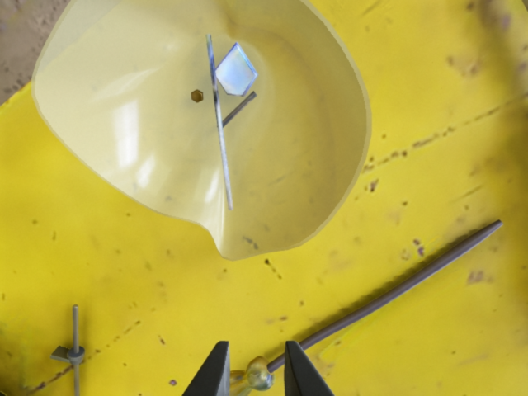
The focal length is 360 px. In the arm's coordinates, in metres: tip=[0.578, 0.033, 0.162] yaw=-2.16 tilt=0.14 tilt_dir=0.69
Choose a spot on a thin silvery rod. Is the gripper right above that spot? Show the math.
Thin silvery rod: pixel (217, 99)
Where the gripper would land: (279, 234)
Error right in the picture ~ -0.028 m
Error up in the picture ~ 0.065 m
Picture right, in the arm's axes = (cos(yaw), sin(yaw)) = (cos(-2.16), sin(-2.16)) = (-0.556, -0.831)
Picture up, in the arm's axes = (-sin(yaw), cos(yaw)) = (0.831, -0.556)
Move = error right * picture right + error up * picture up = -0.028 * (-0.556, -0.831) + 0.065 * (0.831, -0.556) = (0.070, -0.013) m
New position = tip + move = (0.578, 0.033) + (0.070, -0.013) = (0.648, 0.020) m
Length of the move = sqrt(0.070**2 + (-0.013)**2) = 0.071 m
Lined up (within 0.02 m)? 0.071 >= 0.02, so no
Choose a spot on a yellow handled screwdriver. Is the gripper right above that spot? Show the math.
Yellow handled screwdriver: pixel (455, 251)
Where the gripper would land: (279, 234)
Error right in the picture ~ 0.082 m
Error up in the picture ~ 0.000 m
Picture right, in the arm's axes = (cos(yaw), sin(yaw)) = (cos(-2.16), sin(-2.16)) = (-0.556, -0.831)
Picture up, in the arm's axes = (-sin(yaw), cos(yaw)) = (0.831, -0.556)
Move = error right * picture right + error up * picture up = 0.082 * (-0.556, -0.831) + 0.000 * (0.831, -0.556) = (-0.046, -0.068) m
New position = tip + move = (0.578, 0.033) + (-0.046, -0.068) = (0.532, -0.035) m
Length of the move = sqrt((-0.046)**2 + (-0.068)**2) = 0.082 m
Lined up (within 0.02 m)? 0.082 >= 0.02, so no
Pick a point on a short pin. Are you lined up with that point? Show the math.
Short pin: pixel (247, 101)
Where the gripper would land: (279, 234)
Error right in the picture ~ -0.015 m
Error up in the picture ~ 0.064 m
Picture right, in the arm's axes = (cos(yaw), sin(yaw)) = (cos(-2.16), sin(-2.16)) = (-0.556, -0.831)
Picture up, in the arm's axes = (-sin(yaw), cos(yaw)) = (0.831, -0.556)
Move = error right * picture right + error up * picture up = -0.015 * (-0.556, -0.831) + 0.064 * (0.831, -0.556) = (0.062, -0.023) m
New position = tip + move = (0.578, 0.033) + (0.062, -0.023) = (0.640, 0.010) m
Length of the move = sqrt(0.062**2 + (-0.023)**2) = 0.066 m
Lined up (within 0.02 m)? 0.066 >= 0.02, so no
